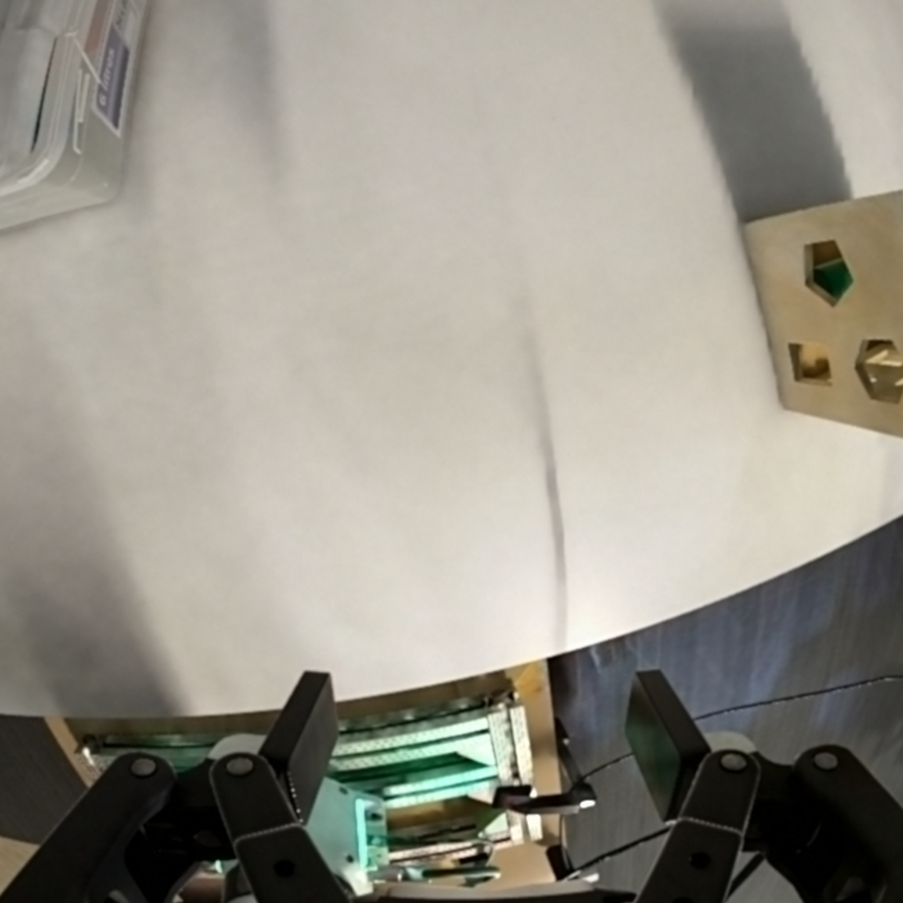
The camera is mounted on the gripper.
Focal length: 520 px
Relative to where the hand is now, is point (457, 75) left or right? left
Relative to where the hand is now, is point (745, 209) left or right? right
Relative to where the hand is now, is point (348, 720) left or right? left
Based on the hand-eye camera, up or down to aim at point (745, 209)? up
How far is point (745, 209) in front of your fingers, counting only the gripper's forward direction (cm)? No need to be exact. ~20 centimeters
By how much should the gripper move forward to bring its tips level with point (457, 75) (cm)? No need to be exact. ~15 centimeters
